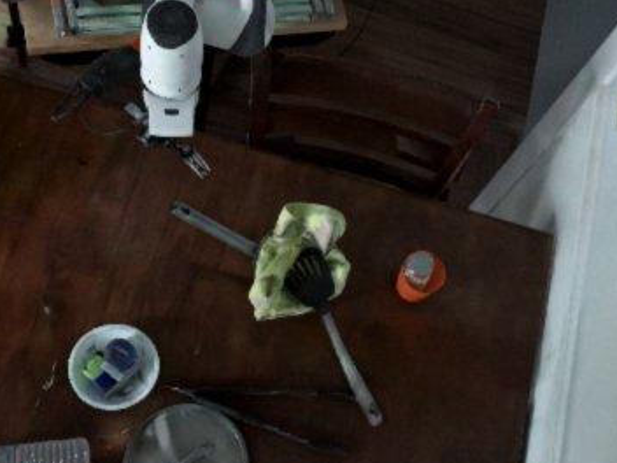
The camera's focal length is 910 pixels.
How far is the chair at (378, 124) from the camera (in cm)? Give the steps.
Actual size ≈ 40.7 cm
Edges: (250, 87), (471, 151)
Size in pixels = √((471 − 250)² + (151 − 87)²) = 230 px
Depth = focal length × actual size ÷ size in pixels = 910 × 40.7 ÷ 230 = 161.0 cm
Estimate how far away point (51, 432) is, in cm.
141.5
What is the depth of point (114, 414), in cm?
144.6
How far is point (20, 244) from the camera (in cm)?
150.7
